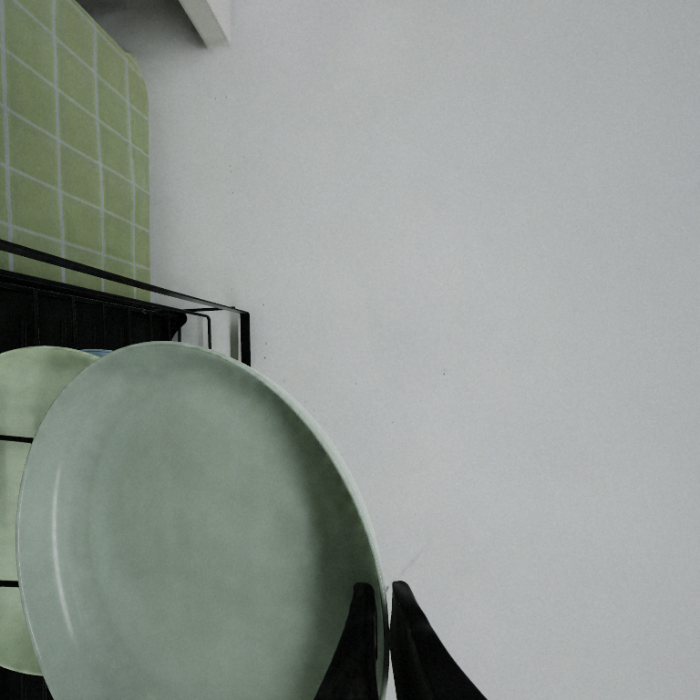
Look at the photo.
straight-line distance the spot at 668,258 to the black dish rack seen at 28,252 (mm): 545
camera range to the black dish rack seen at 28,252 (mm): 152
estimated depth of the spot at 148,51 (mm): 444
farther from viewpoint the spot at 668,258 vs the spot at 241,423: spot at 668,258
measured distance the spot at 97,476 to the spot at 416,418 (mm): 309
true distance the spot at 241,423 to the spot at 542,125 (mm): 461
